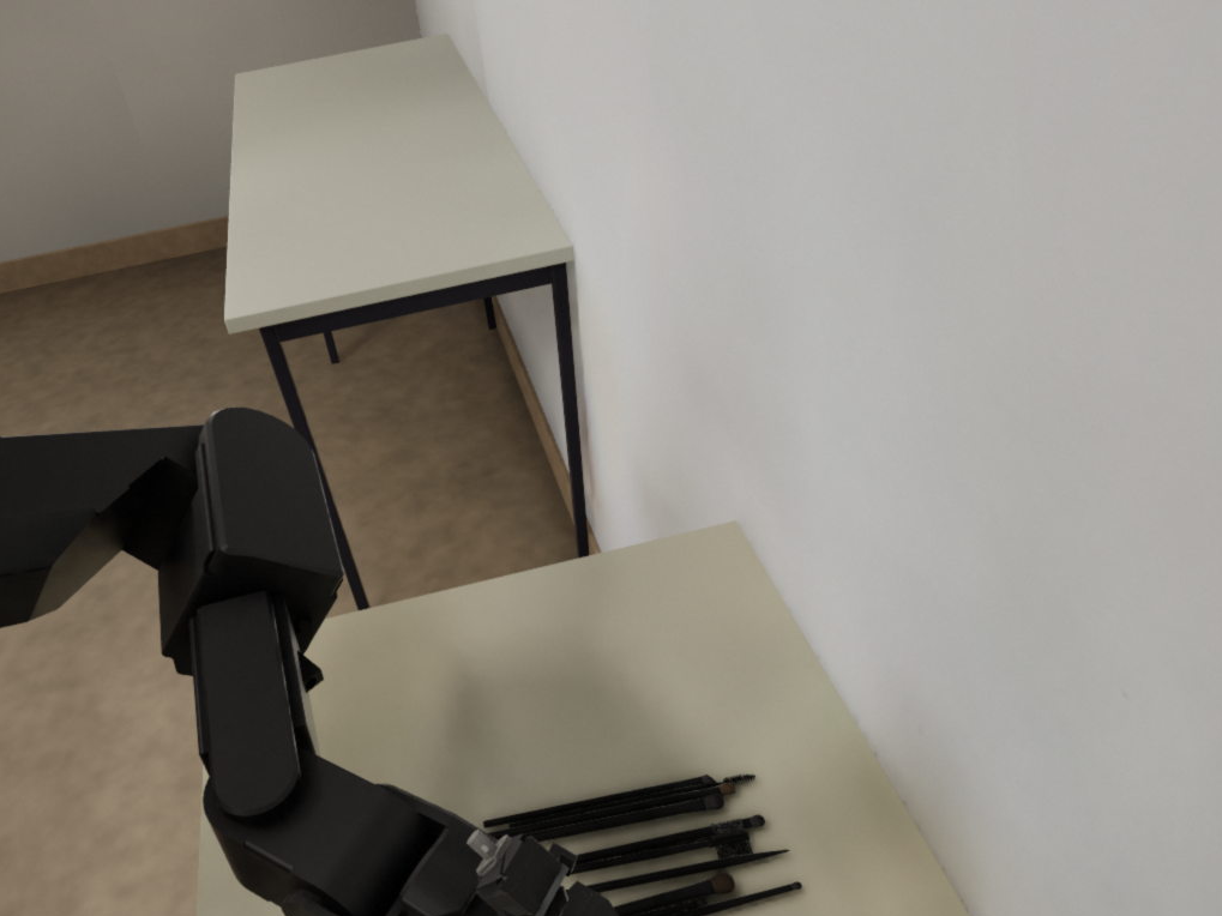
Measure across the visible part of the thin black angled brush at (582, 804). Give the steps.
Real size ≈ 17.4 cm
Opposite edges: (483, 824), (713, 778)
Size in the image = √((713 - 483)² + (824 - 778)²) = 235 px
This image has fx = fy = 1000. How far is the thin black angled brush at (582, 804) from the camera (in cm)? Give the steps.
Depth = focal length × real size / size in the image = 1000 × 17.4 / 235 = 74.0 cm
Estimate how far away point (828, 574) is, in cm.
75.9
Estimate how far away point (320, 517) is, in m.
0.65
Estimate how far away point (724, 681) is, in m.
0.81
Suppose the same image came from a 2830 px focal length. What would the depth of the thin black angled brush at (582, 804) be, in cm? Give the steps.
Depth = focal length × real size / size in the image = 2830 × 17.4 / 235 = 209.5 cm
